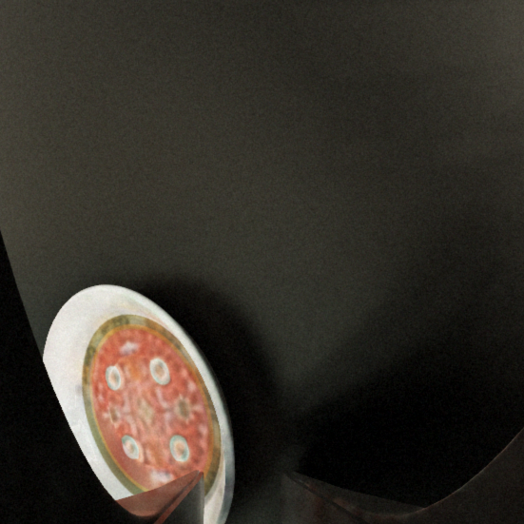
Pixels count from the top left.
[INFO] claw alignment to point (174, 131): 2 cm left / 8 cm up
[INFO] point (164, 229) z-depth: 14 cm
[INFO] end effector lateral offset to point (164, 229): 2 cm left
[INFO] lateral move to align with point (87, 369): 5 cm left
